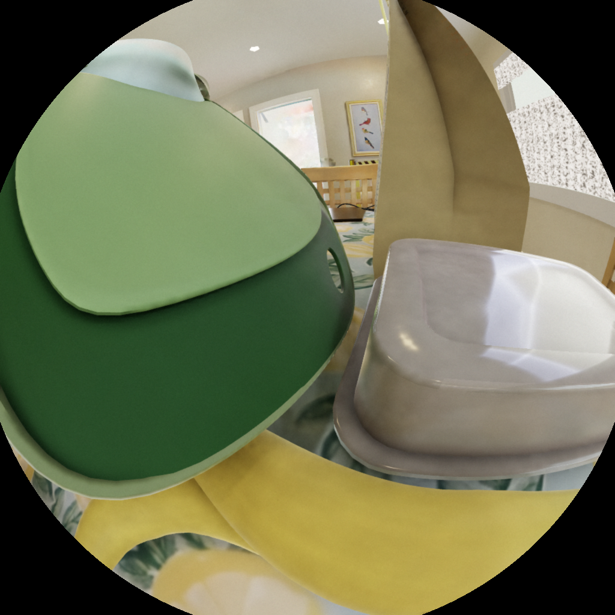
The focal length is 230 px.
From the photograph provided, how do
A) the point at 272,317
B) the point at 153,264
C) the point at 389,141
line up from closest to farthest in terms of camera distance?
1. the point at 153,264
2. the point at 272,317
3. the point at 389,141

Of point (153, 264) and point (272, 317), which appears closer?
point (153, 264)

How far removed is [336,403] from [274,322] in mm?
41

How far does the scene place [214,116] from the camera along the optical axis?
0.397 feet

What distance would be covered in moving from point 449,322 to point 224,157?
0.402 ft

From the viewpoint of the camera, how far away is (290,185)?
0.502 ft

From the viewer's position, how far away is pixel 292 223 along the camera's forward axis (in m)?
0.109

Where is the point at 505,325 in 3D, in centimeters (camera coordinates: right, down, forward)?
(7.0, 0.6, 5.8)

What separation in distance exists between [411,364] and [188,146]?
0.373ft

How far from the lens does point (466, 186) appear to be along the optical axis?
0.513ft

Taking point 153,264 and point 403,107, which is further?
point 403,107

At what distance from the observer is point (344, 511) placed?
0.088 feet

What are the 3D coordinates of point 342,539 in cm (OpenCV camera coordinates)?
(0.6, 3.7, 2.2)

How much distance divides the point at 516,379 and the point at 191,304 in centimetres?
8.0

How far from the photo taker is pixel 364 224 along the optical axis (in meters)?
0.487

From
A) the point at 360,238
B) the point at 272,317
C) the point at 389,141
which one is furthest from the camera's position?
the point at 360,238

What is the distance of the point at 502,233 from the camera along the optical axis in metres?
0.152

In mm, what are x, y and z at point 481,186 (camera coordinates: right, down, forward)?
(164, -114, 146)

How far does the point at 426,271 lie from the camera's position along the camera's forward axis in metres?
0.101

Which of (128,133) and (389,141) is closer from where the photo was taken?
(128,133)

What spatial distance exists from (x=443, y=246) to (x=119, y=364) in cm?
16.1

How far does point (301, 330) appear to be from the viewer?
2.82 inches
